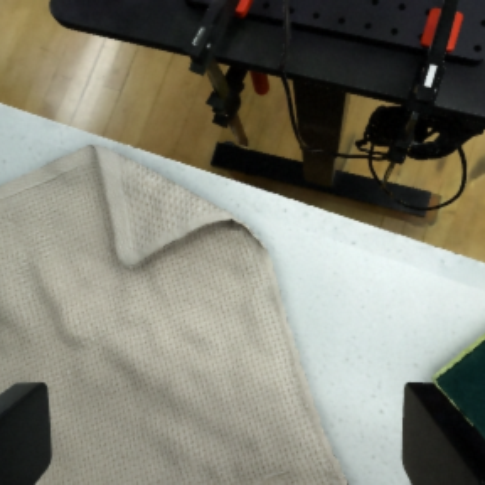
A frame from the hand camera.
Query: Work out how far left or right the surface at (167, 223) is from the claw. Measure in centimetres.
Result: left by 6.5 centimetres
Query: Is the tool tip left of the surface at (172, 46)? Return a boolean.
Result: false
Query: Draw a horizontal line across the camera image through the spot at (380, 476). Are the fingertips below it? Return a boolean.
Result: false
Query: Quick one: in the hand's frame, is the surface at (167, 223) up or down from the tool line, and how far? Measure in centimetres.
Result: up by 3.5 centimetres
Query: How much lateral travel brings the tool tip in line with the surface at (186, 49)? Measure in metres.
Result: left by 0.064 metres
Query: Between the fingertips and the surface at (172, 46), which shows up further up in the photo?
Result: the surface at (172, 46)
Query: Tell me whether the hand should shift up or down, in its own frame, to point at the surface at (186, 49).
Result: up
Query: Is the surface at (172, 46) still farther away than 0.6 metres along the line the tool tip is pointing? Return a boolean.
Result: false
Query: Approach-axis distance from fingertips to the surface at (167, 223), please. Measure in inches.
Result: 8.2 inches
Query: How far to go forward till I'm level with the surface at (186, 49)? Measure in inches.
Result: 11.5 inches
